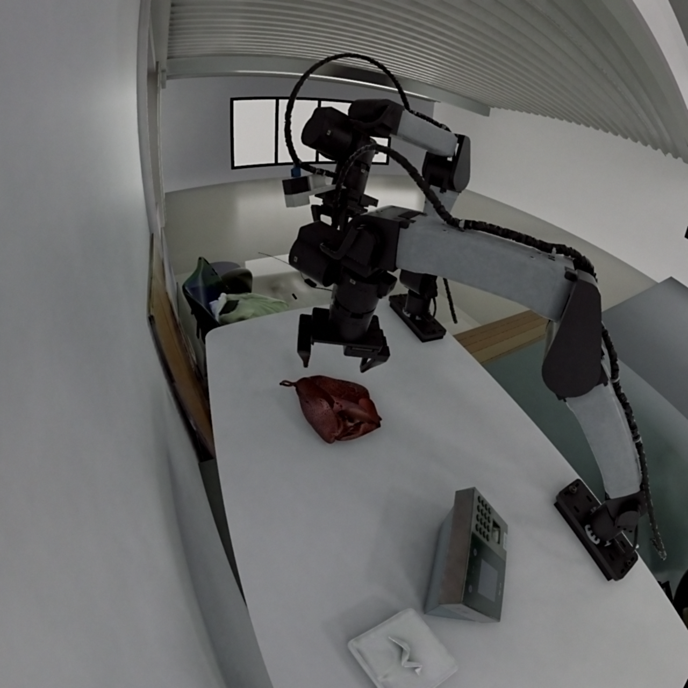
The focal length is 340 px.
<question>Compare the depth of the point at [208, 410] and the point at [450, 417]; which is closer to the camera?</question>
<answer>The point at [450, 417]</answer>
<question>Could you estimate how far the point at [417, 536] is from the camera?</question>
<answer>~425 millimeters</answer>
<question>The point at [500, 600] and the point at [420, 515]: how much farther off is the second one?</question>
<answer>~141 millimeters</answer>
